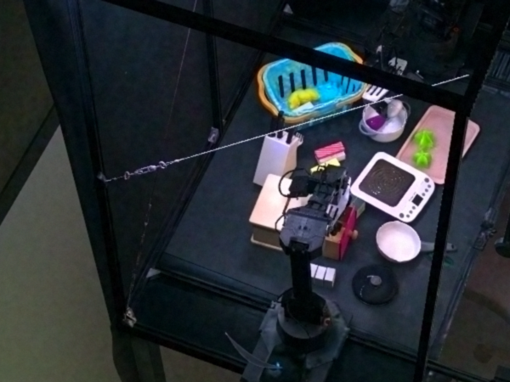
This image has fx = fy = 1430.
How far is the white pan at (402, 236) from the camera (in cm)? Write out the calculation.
Physical span ≈ 11.5 cm
Opposite edges: (378, 229), (416, 255)
Span in pixels = √((416 - 378)² + (255 - 229)²) = 46 px
Depth = focal length · physical span / span in pixels = 1430 · 11.5 / 46 = 357.5 cm
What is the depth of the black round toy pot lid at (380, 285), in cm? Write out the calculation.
Physical span ≈ 11.7 cm
Opposite edges: (352, 285), (399, 285)
Span in pixels = 399 - 352 = 47 px
Depth = focal length · physical span / span in pixels = 1430 · 11.7 / 47 = 356.0 cm
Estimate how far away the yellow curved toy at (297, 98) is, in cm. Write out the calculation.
Physical span ≈ 8.4 cm
Opposite edges: (287, 103), (316, 91)
Span in pixels = √((316 - 287)² + (103 - 91)²) = 31 px
Depth = focal length · physical span / span in pixels = 1430 · 8.4 / 31 = 387.5 cm
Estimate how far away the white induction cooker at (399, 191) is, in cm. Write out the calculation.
Physical span ≈ 18.4 cm
Opposite edges: (362, 171), (424, 205)
Span in pixels = √((424 - 362)² + (205 - 171)²) = 71 px
Depth = focal length · physical span / span in pixels = 1430 · 18.4 / 71 = 370.6 cm
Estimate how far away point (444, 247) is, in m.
2.599
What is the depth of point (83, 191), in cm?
297.4
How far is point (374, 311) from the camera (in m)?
3.505
